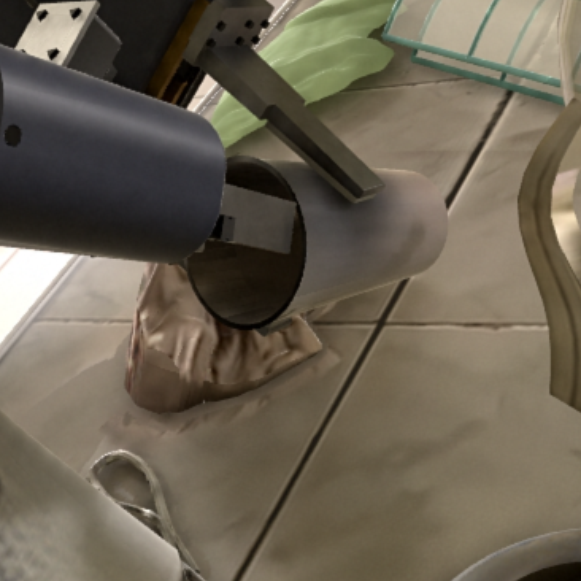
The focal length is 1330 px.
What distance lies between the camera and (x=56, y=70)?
1.085 ft

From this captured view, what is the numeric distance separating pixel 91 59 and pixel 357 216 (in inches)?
5.29

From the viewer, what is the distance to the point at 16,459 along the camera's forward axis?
519 millimetres

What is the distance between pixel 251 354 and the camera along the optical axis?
2.384 ft

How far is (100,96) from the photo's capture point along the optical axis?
1.111 feet

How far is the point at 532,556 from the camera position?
53.3cm

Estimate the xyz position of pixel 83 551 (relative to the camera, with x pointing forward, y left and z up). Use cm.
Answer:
(53.3, 8.3, -10.4)

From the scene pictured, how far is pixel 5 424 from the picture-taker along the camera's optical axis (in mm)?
525

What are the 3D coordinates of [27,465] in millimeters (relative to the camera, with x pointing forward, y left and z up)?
(523, 103, -69)

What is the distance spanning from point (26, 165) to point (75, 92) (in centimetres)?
2.6

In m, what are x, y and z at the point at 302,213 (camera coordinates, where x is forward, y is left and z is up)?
(0.483, -0.004, 0.028)

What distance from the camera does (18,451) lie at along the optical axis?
522 millimetres

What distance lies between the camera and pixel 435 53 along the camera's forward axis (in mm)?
939

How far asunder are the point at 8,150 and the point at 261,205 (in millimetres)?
164

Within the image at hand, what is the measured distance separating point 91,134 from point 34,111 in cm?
1.9

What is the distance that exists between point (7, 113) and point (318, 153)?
0.21 metres

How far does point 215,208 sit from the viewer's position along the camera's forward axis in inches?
14.60
